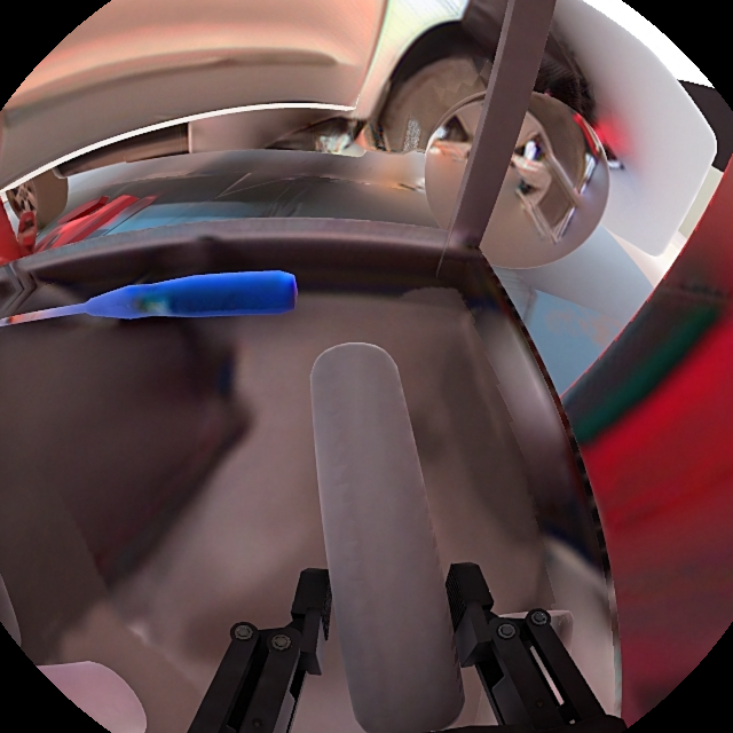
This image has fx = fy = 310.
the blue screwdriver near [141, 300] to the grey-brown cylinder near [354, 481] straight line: 8.0 in
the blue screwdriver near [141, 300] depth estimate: 7.0 in
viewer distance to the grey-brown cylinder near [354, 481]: 3.2 in
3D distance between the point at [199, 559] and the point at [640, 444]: 11.5 in
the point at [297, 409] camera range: 6.6 in
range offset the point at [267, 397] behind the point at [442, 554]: 1.7 in
